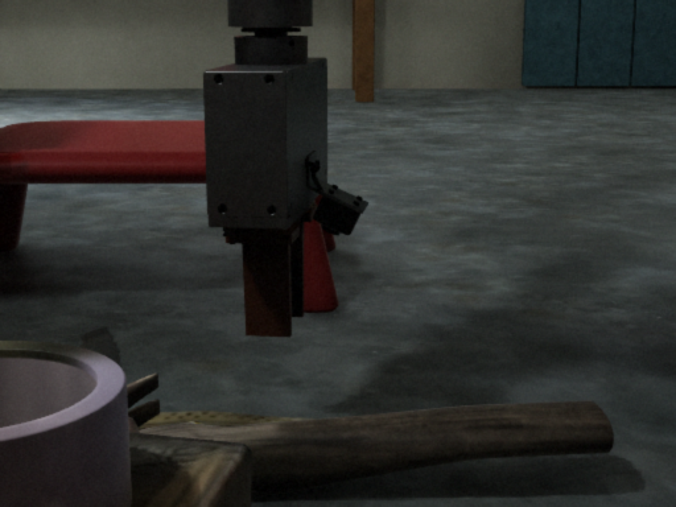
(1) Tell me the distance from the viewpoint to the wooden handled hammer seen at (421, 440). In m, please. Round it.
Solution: 0.61
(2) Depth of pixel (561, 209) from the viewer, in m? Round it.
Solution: 1.43
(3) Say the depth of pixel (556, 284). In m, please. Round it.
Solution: 1.07
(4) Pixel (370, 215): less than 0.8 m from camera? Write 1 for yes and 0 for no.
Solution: 0
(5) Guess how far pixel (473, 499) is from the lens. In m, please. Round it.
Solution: 0.62
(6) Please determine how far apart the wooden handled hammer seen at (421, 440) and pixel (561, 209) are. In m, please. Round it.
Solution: 0.87
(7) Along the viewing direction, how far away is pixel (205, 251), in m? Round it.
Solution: 1.20
